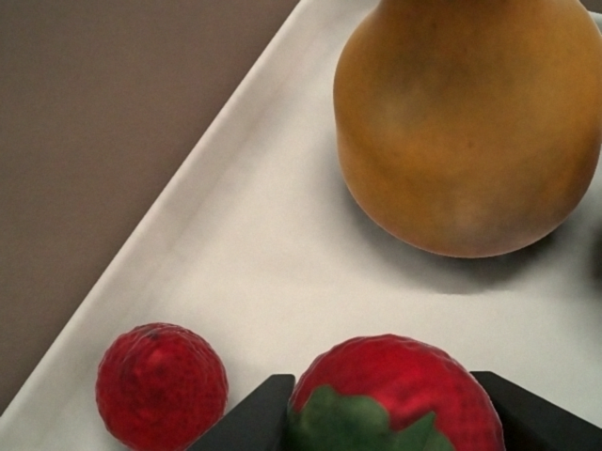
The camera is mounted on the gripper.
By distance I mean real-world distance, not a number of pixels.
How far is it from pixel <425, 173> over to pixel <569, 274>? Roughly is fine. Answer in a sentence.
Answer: I'd say 6 cm.
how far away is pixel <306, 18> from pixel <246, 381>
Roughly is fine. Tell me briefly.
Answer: Roughly 13 cm.
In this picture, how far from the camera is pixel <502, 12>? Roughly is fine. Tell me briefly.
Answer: About 13 cm from the camera.
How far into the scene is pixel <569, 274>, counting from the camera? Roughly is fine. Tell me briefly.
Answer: Estimated at 18 cm.
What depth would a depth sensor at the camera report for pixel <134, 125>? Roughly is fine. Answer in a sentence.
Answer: I'd say 23 cm.
